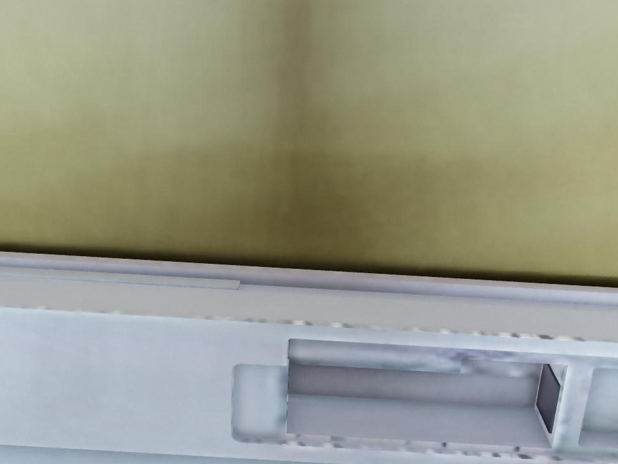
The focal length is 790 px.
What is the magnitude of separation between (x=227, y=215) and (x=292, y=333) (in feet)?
0.08

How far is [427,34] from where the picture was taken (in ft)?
0.37

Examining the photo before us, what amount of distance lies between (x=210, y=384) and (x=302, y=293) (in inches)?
0.74

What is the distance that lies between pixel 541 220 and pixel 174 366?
6.0 cm

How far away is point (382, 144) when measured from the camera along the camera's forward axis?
0.391ft

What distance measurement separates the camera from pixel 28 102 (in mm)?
119

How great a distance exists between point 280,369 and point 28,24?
0.06 meters

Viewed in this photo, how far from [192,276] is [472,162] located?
0.05 metres

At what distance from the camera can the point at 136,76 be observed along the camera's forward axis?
0.384 feet

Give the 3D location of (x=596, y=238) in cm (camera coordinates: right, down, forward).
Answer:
(4.5, 0.1, 12.3)

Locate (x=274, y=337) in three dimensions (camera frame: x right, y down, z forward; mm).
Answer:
(-5, 14, 108)

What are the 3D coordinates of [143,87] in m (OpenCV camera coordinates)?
(-0.024, -0.021, 0.117)

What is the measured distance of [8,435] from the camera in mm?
114

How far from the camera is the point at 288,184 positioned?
0.12 metres

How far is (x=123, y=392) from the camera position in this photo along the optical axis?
0.11m

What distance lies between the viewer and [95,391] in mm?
111

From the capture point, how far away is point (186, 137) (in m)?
0.12

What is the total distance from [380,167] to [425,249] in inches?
0.60
